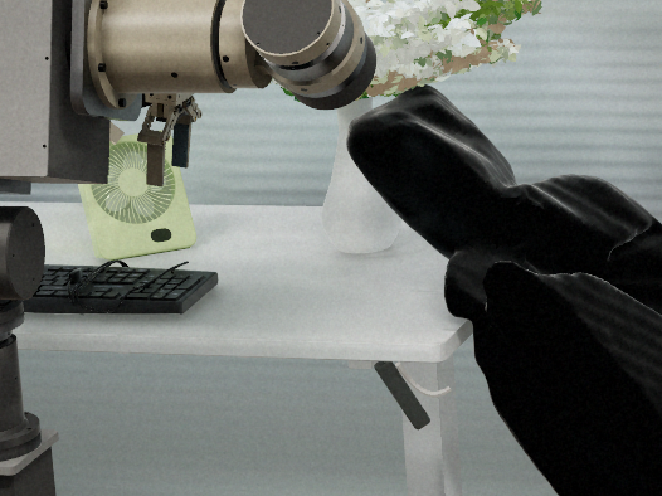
How far away does the white flower bouquet located at x=443, y=47 sit from the point where this was shot in cm?

417 cm

Work out how far the point at x=510, y=189 is from the white flower bouquet located at x=443, y=47. I need it in cm.

21 cm

am i right that the point at x=332, y=225 is further from camera than the point at x=282, y=42

yes

Give the depth of the point at x=510, y=189 relative to the camera. I need it in cm.

410 cm

Say whether the point at x=551, y=405 is located less than 200 cm from the camera that shot this.

no

Quick one: depth of the point at x=634, y=414 in cm?

392 cm

The point at x=488, y=191 is how far from the point at x=551, y=405 in cm?

29 cm

